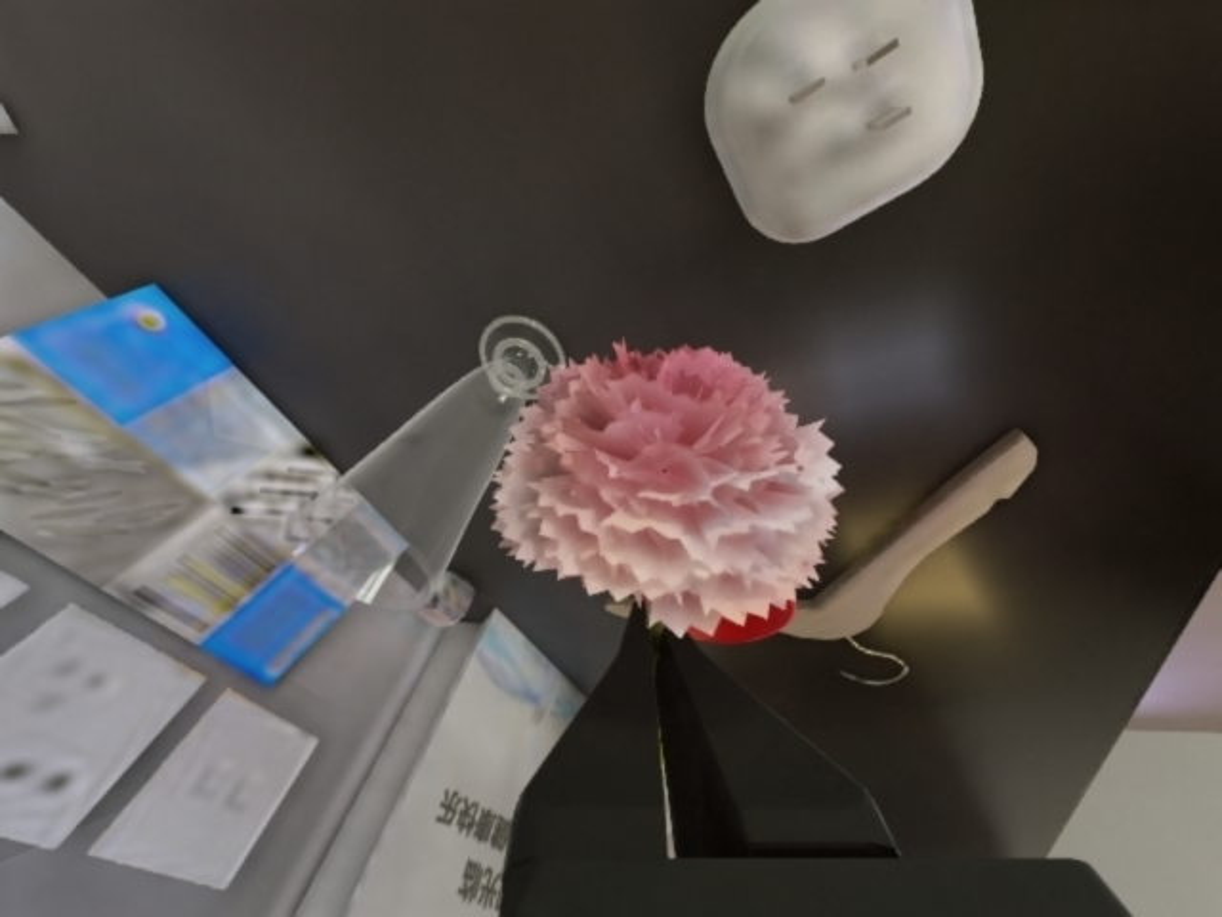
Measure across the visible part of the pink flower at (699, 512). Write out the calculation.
Actual size ~ 5.6 cm
Edges: (536, 385), (796, 588)
Size in the image = sqrt((796 - 536)**2 + (588 - 385)**2) = 330 px
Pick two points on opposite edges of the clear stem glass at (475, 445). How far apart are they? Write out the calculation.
Actual size ~ 15.7 cm
Edges: (332, 586), (566, 357)
Size in the image = sqrt((566 - 332)**2 + (586 - 357)**2) = 327 px
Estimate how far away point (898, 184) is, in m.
0.111
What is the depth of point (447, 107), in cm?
17.8
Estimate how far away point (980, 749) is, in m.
0.433
